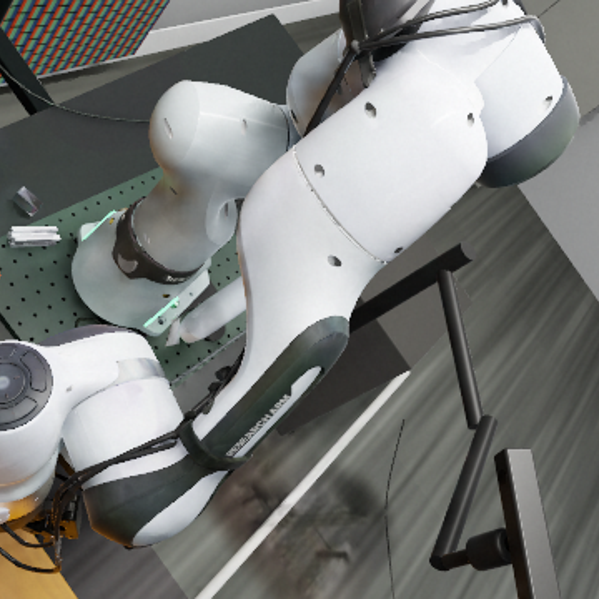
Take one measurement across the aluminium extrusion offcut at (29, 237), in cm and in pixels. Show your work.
True size ≈ 6.9 cm
Opposite edges: (6, 237), (59, 237)
Apparent size = 59 − 6 = 53 px
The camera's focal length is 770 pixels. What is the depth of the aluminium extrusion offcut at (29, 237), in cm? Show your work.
Depth = focal length × true size / apparent size = 770 × 6.9 / 53 = 100.2 cm
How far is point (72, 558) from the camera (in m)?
1.760
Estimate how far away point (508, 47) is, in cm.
54.7
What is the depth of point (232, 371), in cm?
61.2
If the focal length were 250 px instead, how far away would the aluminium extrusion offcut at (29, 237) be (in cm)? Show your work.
Depth = focal length × true size / apparent size = 250 × 6.9 / 53 = 32.5 cm
